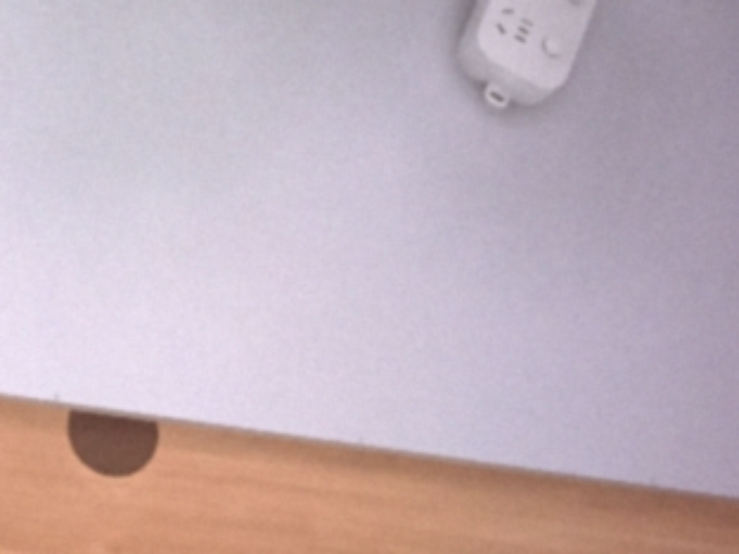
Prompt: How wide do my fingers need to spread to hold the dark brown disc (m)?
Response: 0.04 m

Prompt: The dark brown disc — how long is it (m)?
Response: 0.05 m

